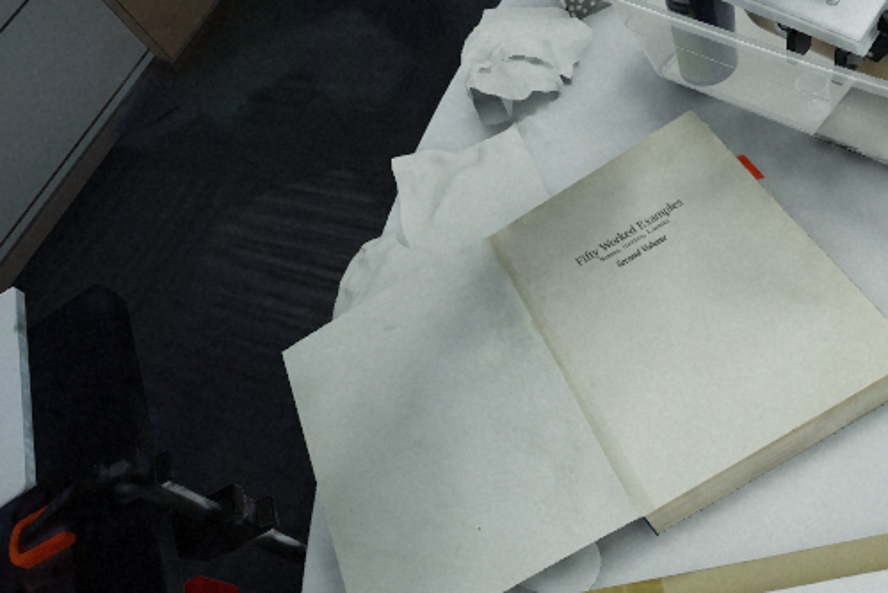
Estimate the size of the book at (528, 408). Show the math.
True span: about 36.3 cm
Edges: (329, 526), (814, 241)
Span in the image = sqrt((814 - 329)^2 + (526 - 241)^2) = 563 px
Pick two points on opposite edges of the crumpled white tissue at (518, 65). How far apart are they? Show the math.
True span: about 10.2 cm
Edges: (461, 65), (572, 65)
Span in the image = 572 - 461 = 111 px
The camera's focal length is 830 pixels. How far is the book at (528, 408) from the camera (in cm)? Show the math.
Depth = focal length * true span / span in the image = 830 * 36.3 / 563 = 53.5 cm
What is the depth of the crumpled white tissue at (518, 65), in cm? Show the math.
Depth = focal length * true span / span in the image = 830 * 10.2 / 111 = 76.3 cm
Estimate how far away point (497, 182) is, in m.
0.719
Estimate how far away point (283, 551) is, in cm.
59.0
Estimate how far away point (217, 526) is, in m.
0.523
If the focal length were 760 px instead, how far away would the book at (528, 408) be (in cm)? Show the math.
Depth = focal length * true span / span in the image = 760 * 36.3 / 563 = 49.0 cm
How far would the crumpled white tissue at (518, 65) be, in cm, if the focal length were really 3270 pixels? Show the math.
Depth = focal length * true span / span in the image = 3270 * 10.2 / 111 = 300.5 cm
